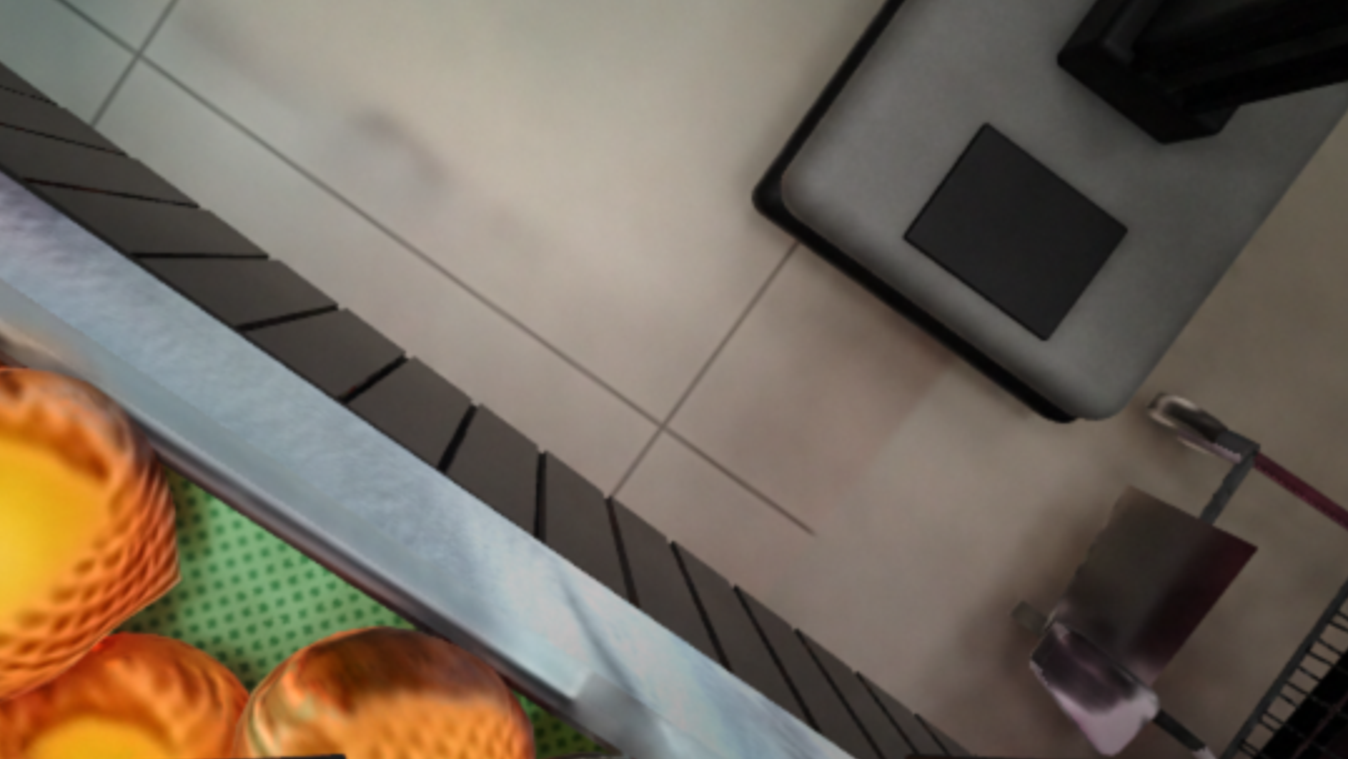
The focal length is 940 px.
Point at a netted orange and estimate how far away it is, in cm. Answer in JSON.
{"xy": [16, 492], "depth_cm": 25.9}
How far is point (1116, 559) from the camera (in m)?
1.121
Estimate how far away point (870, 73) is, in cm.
100.7
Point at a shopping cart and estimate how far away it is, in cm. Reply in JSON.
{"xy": [1108, 637], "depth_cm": 112.5}
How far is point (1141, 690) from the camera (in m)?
1.059
